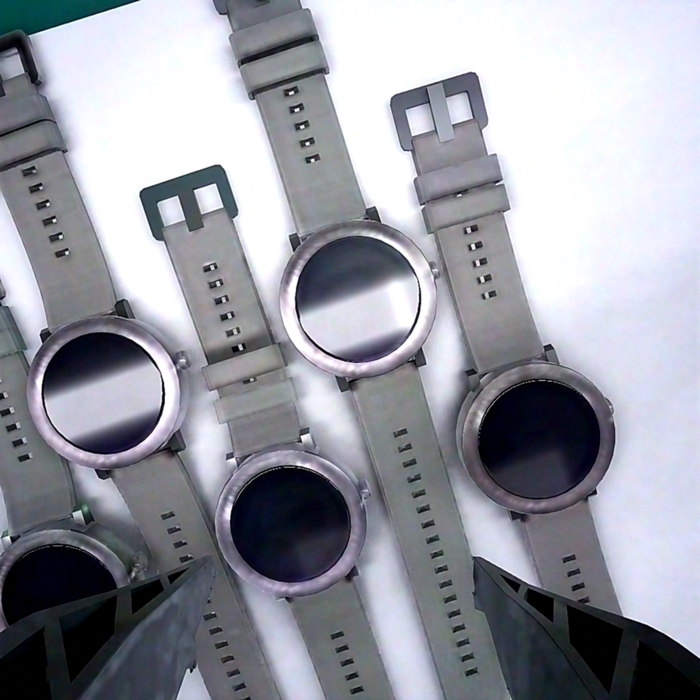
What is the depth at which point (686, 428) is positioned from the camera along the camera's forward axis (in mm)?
174

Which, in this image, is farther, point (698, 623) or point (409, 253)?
point (698, 623)

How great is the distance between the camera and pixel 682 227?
0.169m

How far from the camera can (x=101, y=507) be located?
0.178m

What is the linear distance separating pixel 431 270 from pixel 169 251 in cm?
8.1

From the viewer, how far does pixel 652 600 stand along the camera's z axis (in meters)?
0.180

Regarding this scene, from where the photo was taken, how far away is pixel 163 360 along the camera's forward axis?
0.528 ft

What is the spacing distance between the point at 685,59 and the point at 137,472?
0.212 meters

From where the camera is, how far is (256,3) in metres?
0.159

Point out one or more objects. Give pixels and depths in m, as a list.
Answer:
- grey watch (286,547): 0.164 m

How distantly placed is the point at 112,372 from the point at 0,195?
68mm

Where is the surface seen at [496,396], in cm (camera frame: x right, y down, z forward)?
(4.4, 1.4, 16.1)

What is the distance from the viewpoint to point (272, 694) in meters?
0.180

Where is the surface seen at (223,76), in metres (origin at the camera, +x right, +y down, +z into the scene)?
(-0.039, -0.084, 0.165)

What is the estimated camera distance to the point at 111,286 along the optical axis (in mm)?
167

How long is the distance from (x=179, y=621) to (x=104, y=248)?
12.2cm
